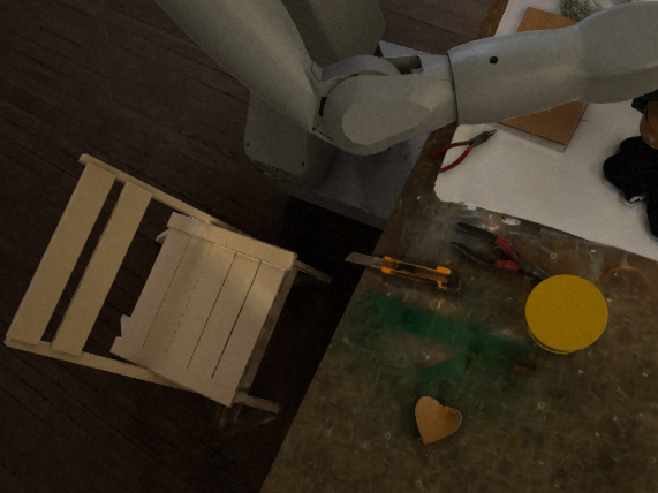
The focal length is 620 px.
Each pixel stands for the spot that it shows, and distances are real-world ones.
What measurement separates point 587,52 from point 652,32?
75 mm

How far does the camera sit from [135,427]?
2.05m

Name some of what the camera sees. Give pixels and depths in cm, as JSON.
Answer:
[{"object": "black rag", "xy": [638, 160], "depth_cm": 106.3}, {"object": "folding chair", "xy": [224, 294], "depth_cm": 157.9}]

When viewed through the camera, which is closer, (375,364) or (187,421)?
(375,364)

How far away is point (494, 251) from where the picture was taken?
1.11 m

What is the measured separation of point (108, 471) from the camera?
2043 millimetres

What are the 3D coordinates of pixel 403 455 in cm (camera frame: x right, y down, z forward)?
(12.9, 36.0, 107.5)

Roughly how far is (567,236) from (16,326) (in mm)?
1134

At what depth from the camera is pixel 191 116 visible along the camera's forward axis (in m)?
2.28

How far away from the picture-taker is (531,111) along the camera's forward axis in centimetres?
78.5

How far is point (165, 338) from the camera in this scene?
1603 millimetres

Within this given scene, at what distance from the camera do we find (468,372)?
3.535 ft

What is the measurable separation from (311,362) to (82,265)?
94.3 cm

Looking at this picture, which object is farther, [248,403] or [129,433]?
[129,433]

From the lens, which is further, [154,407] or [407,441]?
[154,407]

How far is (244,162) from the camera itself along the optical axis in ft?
7.13

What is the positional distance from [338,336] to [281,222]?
3.196ft

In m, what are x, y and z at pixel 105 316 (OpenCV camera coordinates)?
(-0.782, 0.244, 2.184)
